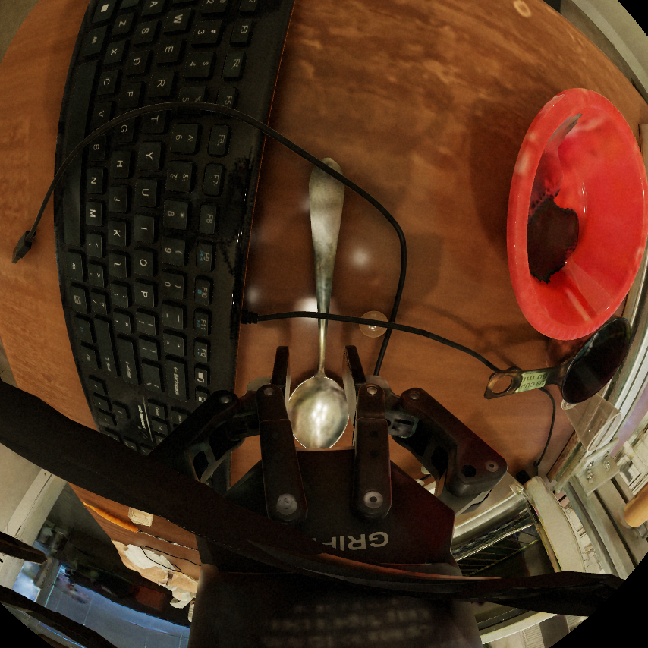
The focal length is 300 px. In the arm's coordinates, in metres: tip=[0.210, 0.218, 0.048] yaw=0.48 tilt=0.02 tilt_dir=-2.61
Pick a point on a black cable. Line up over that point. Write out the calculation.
Black cable: pixel (24, 246)
Going straight down, the gripper lands at: (315, 344)
Error right in the picture ≈ -0.211 m
Error up in the picture ≈ 0.076 m
Picture right, in the arm's axes = (cos(yaw), sin(yaw)) = (cos(0.48), sin(0.48)) = (0.887, 0.462)
Picture up, in the arm's axes = (-sin(yaw), cos(yaw)) = (-0.462, 0.887)
Move = error right × picture right + error up × picture up = -0.211 × (0.887, 0.462) + 0.076 × (-0.462, 0.887) = (-0.222, -0.030) m
New position = tip + move = (0.210, 0.218) + (-0.222, -0.030) = (-0.012, 0.188) m
Length of the move = √((-0.222)² + (-0.030)²) = 0.224 m
Lined up before the move (within 0.02 m)? 0.224 ≥ 0.02, so no
